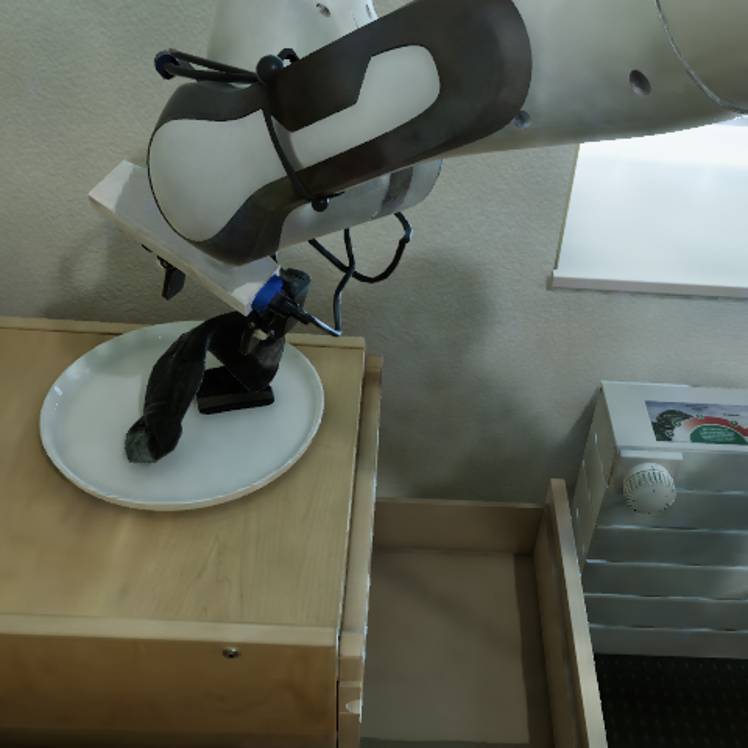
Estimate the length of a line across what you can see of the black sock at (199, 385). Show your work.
Physical size ≈ 8.4 cm
Edge pixels: (177, 339), (214, 414)
Size in the image = √((214 − 177)² + (414 − 339)²) = 84 px
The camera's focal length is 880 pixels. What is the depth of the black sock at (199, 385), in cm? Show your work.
Distance = focal length × physical size / size in the image = 880 × 8.4 / 84 = 88.0 cm
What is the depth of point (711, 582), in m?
1.225
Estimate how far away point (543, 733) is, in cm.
97.2
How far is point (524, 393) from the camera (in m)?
1.166
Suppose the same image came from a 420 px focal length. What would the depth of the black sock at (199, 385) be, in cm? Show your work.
Distance = focal length × physical size / size in the image = 420 × 8.4 / 84 = 42.0 cm
